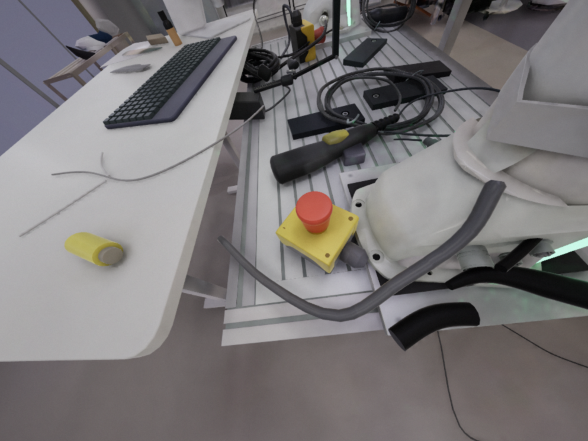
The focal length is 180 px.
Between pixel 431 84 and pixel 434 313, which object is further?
pixel 431 84

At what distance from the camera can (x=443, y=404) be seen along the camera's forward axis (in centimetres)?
67.3

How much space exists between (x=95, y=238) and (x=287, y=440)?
976 millimetres

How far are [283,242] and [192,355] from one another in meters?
1.04

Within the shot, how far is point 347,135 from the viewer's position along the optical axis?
32.4cm

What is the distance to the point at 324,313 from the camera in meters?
0.17

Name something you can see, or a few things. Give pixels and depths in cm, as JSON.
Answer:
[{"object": "white screen", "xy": [183, 4], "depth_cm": 63.6}, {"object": "gray cable", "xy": [483, 201], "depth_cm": 12.1}, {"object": "enabling grip", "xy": [343, 148], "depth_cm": 32.4}, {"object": "keyboard", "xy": [158, 102], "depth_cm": 38.6}, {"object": "emergency stop button", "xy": [324, 227], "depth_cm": 20.1}, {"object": "yellow cylinder", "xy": [87, 248], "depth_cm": 19.5}]

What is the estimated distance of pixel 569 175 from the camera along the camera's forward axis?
4.60 inches

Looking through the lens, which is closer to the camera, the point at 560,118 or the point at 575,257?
the point at 560,118

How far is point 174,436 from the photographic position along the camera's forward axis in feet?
2.55

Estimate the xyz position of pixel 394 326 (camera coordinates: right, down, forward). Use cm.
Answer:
(8.4, 8.9, 15.5)

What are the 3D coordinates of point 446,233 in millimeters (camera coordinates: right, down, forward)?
(138, 11, 164)

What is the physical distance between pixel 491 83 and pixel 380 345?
2186 millimetres

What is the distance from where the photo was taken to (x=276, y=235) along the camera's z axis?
289mm

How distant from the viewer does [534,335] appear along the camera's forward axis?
28.03 inches

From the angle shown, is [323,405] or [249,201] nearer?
[249,201]

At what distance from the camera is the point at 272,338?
0.22 meters

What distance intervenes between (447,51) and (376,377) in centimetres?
141.7
